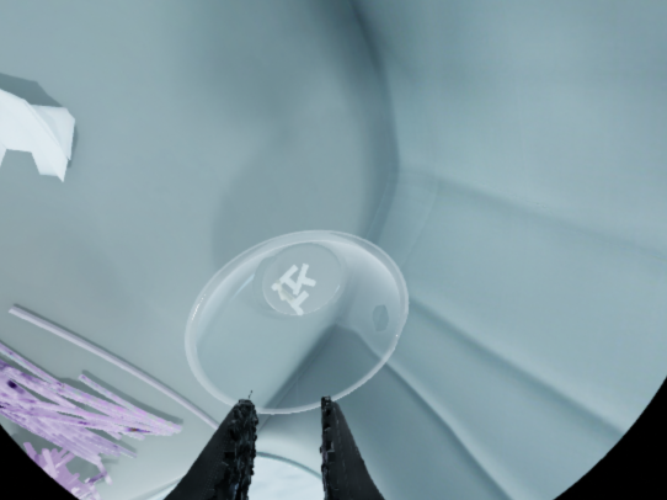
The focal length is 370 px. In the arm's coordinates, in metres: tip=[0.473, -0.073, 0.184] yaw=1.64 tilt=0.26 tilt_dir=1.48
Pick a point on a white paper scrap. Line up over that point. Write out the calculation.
White paper scrap: pixel (10, 116)
Where the gripper would land: (250, 256)
Offset right in the image ≈ -0.079 m
Offset up in the image ≈ 0.068 m
Image right, in the arm's axes = (cos(yaw), sin(yaw)) = (cos(1.64), sin(1.64)) = (-0.069, 0.998)
Image up, in the arm's axes = (-sin(yaw), cos(yaw)) = (-0.998, -0.069)
Move = offset right × image right + offset up × image up = -0.079 × (-0.069, 0.998) + 0.068 × (-0.998, -0.069) = (-0.062, -0.084) m
Goal = tip + move = (0.473, -0.073) + (-0.062, -0.084) = (0.411, -0.157) m
Length of the move = √((-0.062)² + (-0.084)²) = 0.104 m
Lined up to begin with (within 0.02 m)? 0.104 ≥ 0.02, so no
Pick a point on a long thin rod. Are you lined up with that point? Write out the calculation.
Long thin rod: pixel (131, 370)
Where the gripper would land: (250, 256)
Offset right in the image ≈ -0.076 m
Offset up in the image ≈ -0.070 m
Image right, in the arm's axes = (cos(yaw), sin(yaw)) = (cos(1.64), sin(1.64)) = (-0.069, 0.998)
Image up, in the arm's axes = (-sin(yaw), cos(yaw)) = (-0.998, -0.069)
Move = offset right × image right + offset up × image up = -0.076 × (-0.069, 0.998) + (-0.070) × (-0.998, -0.069) = (0.075, -0.071) m
Goal = tip + move = (0.473, -0.073) + (0.075, -0.071) = (0.548, -0.144) m
Length of the move = √(0.075² + (-0.071)²) = 0.103 m
Lined up (within 0.02 m)? 0.103 ≥ 0.02, so no
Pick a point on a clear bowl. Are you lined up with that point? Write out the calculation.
Clear bowl: pixel (227, 323)
Where the gripper would land: (250, 256)
Offset right in the image ≈ -0.016 m
Offset up in the image ≈ -0.034 m
Image right, in the arm's axes = (cos(yaw), sin(yaw)) = (cos(1.64), sin(1.64)) = (-0.069, 0.998)
Image up, in the arm's axes = (-sin(yaw), cos(yaw)) = (-0.998, -0.069)
Move = offset right × image right + offset up × image up = -0.016 × (-0.069, 0.998) + (-0.034) × (-0.998, -0.069) = (0.035, -0.014) m
Goal = tip + move = (0.473, -0.073) + (0.035, -0.014) = (0.508, -0.087) m
Length of the move = √(0.035² + (-0.014)²) = 0.038 m
Lined up (within 0.02 m)? 0.038 ≥ 0.02, so no
